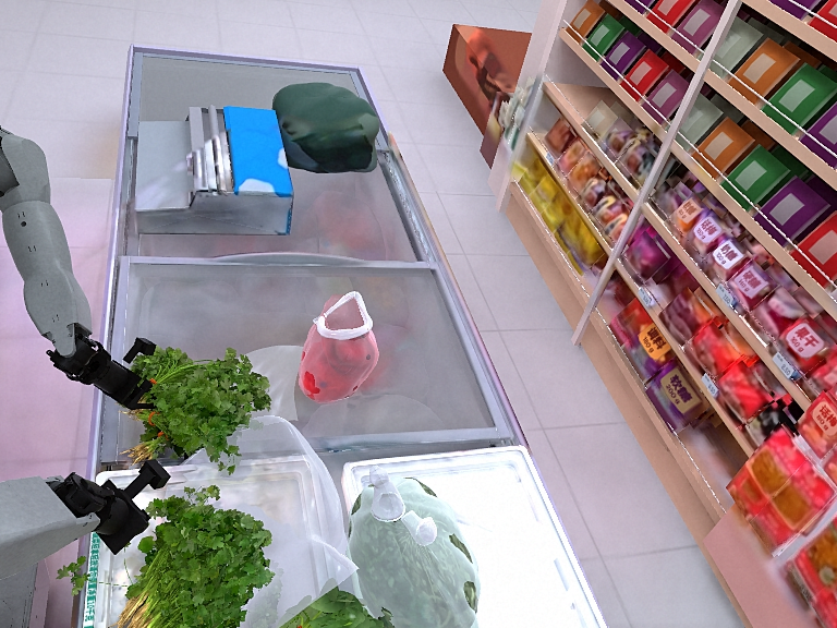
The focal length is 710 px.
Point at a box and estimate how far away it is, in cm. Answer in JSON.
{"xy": [191, 186], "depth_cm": 212.1}
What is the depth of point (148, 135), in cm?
231.0
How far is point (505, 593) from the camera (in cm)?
142.0
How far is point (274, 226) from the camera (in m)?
2.165
